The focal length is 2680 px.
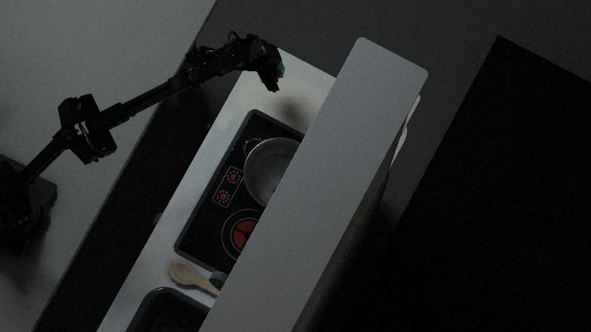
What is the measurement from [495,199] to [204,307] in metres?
0.830

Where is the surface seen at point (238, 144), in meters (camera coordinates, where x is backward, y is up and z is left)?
(-4.413, 0.035, 0.094)

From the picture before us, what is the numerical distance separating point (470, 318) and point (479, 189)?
24.3 centimetres

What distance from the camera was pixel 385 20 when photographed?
5.048 m

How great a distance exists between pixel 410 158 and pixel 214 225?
71.1cm

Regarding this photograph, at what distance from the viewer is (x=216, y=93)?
5.005 metres

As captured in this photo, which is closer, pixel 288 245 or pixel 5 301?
pixel 288 245

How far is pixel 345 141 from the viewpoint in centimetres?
401.5

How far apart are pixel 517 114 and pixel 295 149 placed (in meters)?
0.747

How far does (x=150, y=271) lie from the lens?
4.365m

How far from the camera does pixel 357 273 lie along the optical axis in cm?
494.1

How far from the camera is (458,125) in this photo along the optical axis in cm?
500.3

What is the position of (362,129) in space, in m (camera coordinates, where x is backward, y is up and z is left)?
(-4.020, 0.055, -0.101)

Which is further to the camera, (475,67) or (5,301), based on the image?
(475,67)

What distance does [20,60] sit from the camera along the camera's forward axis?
4554 mm

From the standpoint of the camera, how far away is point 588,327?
4.930 m

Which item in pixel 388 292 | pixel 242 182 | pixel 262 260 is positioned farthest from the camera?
pixel 388 292

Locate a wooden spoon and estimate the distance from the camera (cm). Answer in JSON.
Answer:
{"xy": [184, 268], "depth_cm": 436.2}
